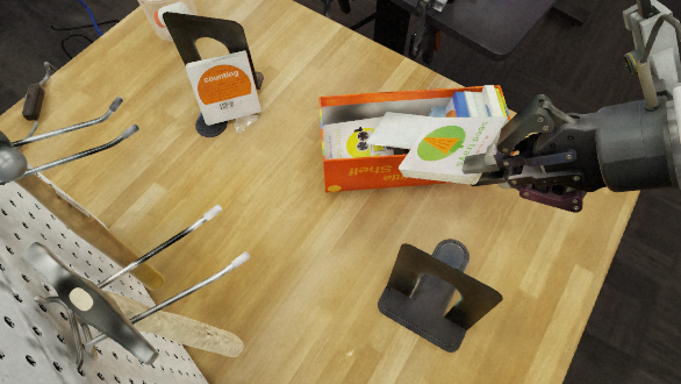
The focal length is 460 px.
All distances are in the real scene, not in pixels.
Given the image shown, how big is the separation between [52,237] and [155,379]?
15.6cm

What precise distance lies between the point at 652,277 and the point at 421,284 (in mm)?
1142

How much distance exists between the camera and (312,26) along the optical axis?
0.841 m

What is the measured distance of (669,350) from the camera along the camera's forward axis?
1.289m

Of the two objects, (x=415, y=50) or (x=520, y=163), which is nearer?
(x=520, y=163)

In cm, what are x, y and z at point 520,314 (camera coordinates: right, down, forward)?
(23.9, 16.2, 60.8)

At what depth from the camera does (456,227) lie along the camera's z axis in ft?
2.176

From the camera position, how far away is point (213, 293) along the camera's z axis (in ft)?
2.043

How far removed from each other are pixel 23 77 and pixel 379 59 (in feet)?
5.129

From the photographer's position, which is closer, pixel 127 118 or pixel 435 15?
pixel 127 118

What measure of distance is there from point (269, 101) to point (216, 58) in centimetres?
11.7

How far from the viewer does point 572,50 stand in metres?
1.790

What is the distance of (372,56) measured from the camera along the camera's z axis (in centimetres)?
80.8

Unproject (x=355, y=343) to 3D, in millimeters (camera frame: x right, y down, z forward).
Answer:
(19, 194, 593)

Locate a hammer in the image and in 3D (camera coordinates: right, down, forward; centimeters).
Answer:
[192, 332], at (-12.3, 11.6, 39.0)

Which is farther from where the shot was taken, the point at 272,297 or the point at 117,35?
the point at 117,35

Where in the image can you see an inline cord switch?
[33, 93]

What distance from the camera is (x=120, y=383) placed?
32.5cm

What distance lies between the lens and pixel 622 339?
130.4cm

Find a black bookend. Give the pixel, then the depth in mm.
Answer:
(435,285), 624 mm
